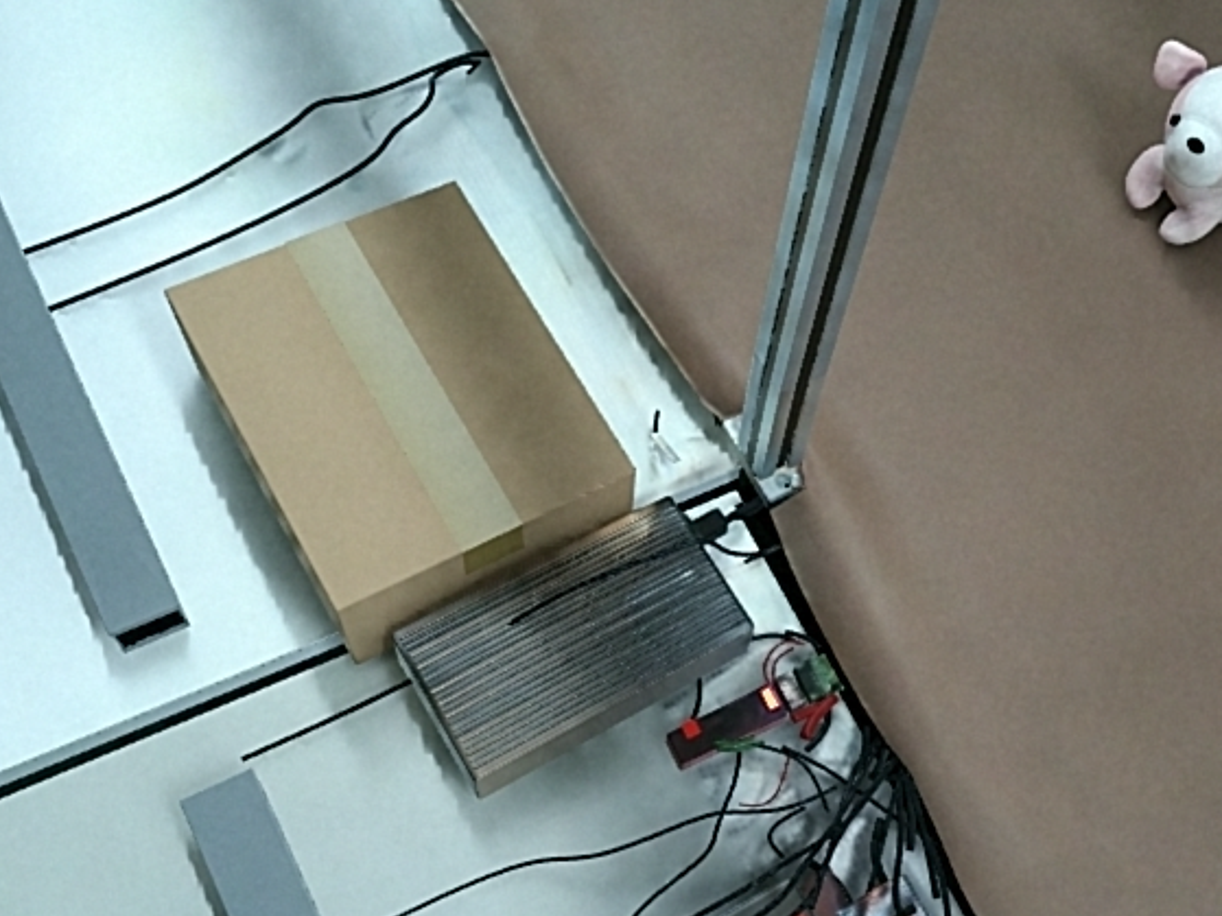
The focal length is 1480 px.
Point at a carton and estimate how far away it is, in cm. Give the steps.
Location: (438, 379)
Endpoints: (256, 480), (546, 325)
Size in the image = sqrt((546 - 256)^2 + (480 - 325)^2) = 329 px
Physical size ≈ 23.4 cm
Distance from the camera = focal length * physical size / size in the image = 1480 * 23.4 / 329 = 105.3 cm
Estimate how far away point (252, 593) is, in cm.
110.1
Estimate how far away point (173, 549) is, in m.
1.105
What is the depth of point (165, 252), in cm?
120.7
